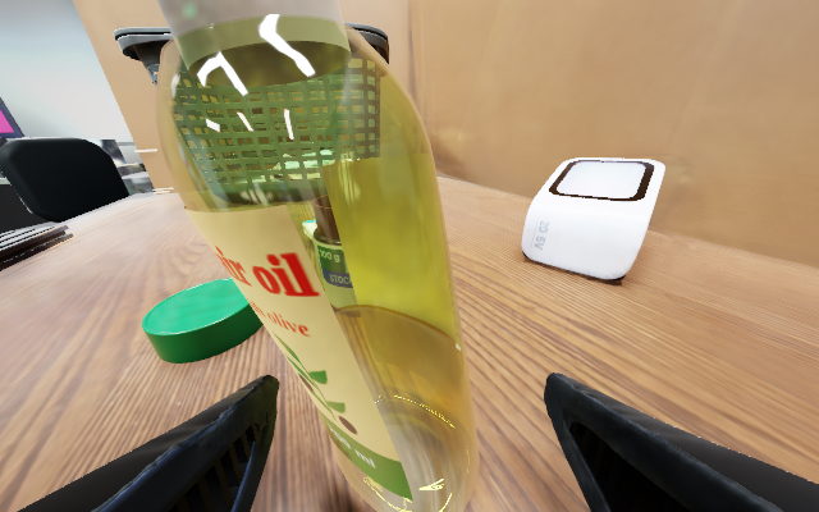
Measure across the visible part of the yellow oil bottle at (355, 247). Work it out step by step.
True size ≈ 4.4 cm
Edge pixels: (226, 271), (446, 231)
Apparent size = √((446 − 226)² + (271 − 231)²) = 224 px
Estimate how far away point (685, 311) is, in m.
0.186
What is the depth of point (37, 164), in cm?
109.6
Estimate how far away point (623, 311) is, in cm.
18.8
